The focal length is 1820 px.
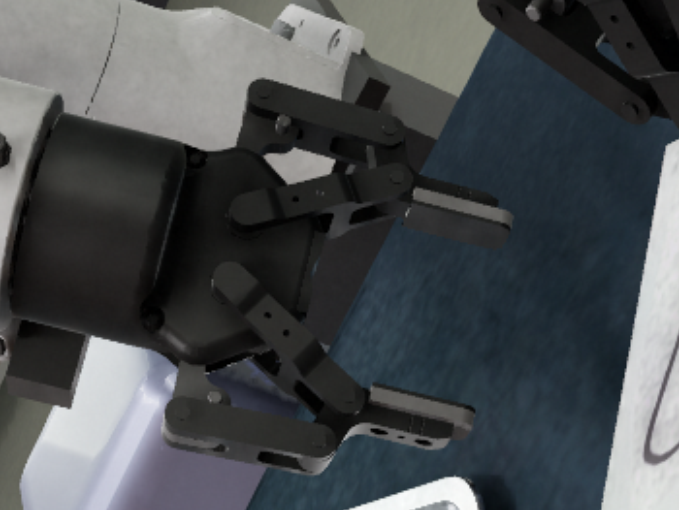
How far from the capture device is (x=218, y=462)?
114.9 centimetres

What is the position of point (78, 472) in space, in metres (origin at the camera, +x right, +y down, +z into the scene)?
(-0.172, 0.143, 1.192)

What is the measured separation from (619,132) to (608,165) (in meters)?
0.015

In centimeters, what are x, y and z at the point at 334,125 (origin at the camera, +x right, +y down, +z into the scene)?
(-0.2, -4.7, 66.1)

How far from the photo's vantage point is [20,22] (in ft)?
3.232

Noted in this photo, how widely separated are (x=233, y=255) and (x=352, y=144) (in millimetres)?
72

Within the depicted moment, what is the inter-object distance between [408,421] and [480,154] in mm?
280

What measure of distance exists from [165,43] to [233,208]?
0.408 metres

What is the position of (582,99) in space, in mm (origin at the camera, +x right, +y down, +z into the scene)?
(107, -68, 807)

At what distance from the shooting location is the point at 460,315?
83.8cm

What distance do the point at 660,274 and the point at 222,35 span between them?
0.447 metres

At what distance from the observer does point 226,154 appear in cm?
65.2

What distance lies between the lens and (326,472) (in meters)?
0.908

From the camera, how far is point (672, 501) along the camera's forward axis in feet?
1.948

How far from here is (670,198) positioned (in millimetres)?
665

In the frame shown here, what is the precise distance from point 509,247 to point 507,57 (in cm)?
12.1

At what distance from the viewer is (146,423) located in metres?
1.135

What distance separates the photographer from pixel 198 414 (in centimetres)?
61.4
